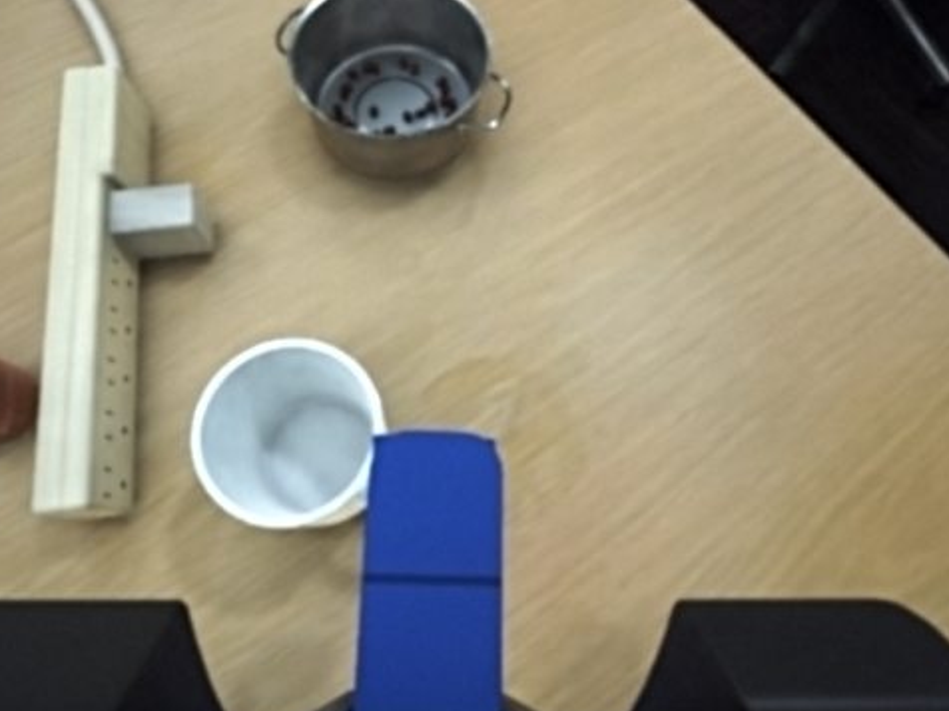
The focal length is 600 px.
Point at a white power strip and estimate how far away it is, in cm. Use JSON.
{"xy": [88, 369], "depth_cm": 30.1}
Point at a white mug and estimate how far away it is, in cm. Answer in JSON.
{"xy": [321, 417], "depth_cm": 33.7}
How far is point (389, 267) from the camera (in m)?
0.372
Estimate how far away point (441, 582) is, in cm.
12.1
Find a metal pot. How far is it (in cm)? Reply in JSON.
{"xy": [375, 82], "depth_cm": 41.4}
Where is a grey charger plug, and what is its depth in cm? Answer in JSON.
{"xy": [188, 216], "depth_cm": 33.6}
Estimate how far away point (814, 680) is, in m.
0.040
